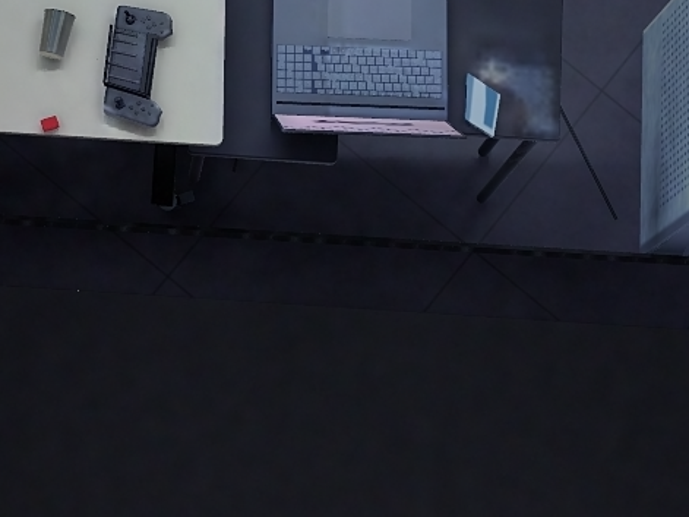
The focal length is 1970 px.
For this image, determine the depth of the laptop at pixel (347, 47). [feet] -> 13.0
Compared with the silver metal cup at pixel (54, 21), is the point at (364, 425) closer to the camera? True or false? -> False.
Which has the larger depth value, the point at (10, 328) or the dark gray game controller at pixel (130, 59)? -> point at (10, 328)
Estimate the distance that separates the dark gray game controller at pixel (130, 59) and the silver metal cup at pixel (54, 21). [feet] -> 0.5
